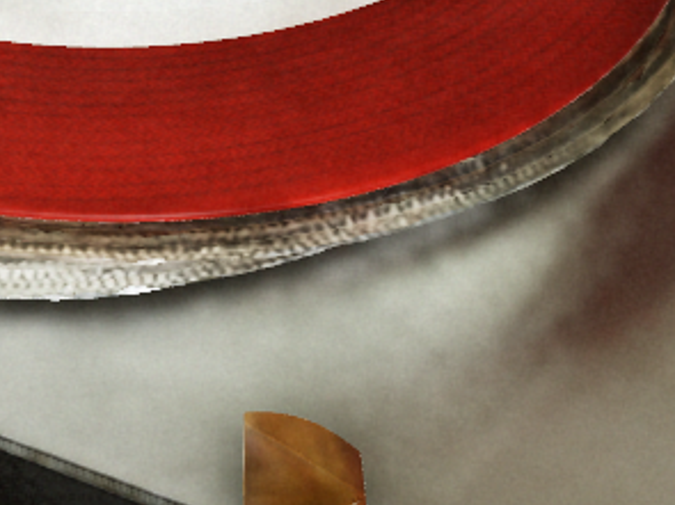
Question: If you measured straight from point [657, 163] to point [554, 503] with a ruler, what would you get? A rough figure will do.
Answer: ~12 centimetres

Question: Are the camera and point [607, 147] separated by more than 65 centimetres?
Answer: no

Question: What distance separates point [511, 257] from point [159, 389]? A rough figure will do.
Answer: ~10 centimetres

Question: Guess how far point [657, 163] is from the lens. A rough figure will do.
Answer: ~33 centimetres

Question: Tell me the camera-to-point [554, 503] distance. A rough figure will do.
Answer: ~26 centimetres

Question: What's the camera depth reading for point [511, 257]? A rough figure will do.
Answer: ~31 centimetres

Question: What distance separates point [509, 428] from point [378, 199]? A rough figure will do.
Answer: ~7 centimetres

